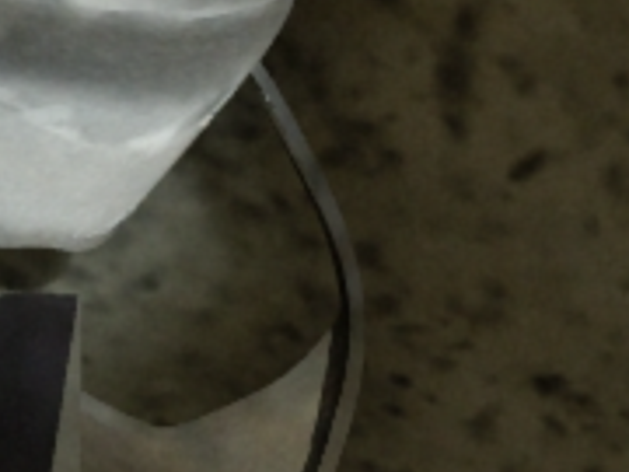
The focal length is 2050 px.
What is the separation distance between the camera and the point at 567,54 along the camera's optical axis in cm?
23.4

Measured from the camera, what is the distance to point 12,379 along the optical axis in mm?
140

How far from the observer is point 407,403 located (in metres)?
0.251

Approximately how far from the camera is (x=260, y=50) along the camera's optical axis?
0.203m

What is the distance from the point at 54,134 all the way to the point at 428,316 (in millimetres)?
59

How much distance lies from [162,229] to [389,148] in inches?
1.11

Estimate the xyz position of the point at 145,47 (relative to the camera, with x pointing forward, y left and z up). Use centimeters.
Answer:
(20.0, 1.6, 1.8)

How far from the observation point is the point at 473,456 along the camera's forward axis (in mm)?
254

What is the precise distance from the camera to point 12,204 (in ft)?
0.691

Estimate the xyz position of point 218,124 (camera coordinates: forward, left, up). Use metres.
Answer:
(0.236, 0.011, 0.013)

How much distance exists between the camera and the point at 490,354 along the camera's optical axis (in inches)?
9.78

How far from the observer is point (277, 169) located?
238mm

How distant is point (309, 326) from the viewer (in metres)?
0.246

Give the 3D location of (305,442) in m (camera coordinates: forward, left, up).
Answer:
(0.212, 0.001, -0.021)
